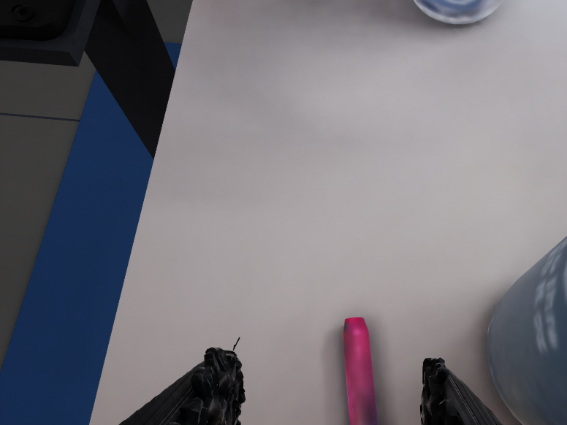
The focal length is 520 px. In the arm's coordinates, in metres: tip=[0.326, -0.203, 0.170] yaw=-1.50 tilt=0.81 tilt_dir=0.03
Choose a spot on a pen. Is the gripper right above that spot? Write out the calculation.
Pen: pixel (358, 341)
Going straight down, the gripper lands at: (320, 400)
Gap right in the picture ~ 0.014 m
Gap up in the picture ~ 0.023 m
Picture right, in the arm's axes = (cos(yaw), sin(yaw)) = (cos(-1.50), sin(-1.50)) = (0.071, -0.997)
Picture up, in the arm's axes = (-sin(yaw), cos(yaw)) = (0.997, 0.071)
Move = gap right * picture right + gap up * picture up = 0.014 * (0.071, -0.997) + 0.023 * (0.997, 0.071) = (0.024, -0.012) m
Goal = tip + move = (0.326, -0.203) + (0.024, -0.012) = (0.350, -0.215) m
Distance to move = sqrt(0.024**2 + (-0.012)**2) = 0.027 m
Lined up (within 0.02 m)? 0.027 >= 0.02, so no
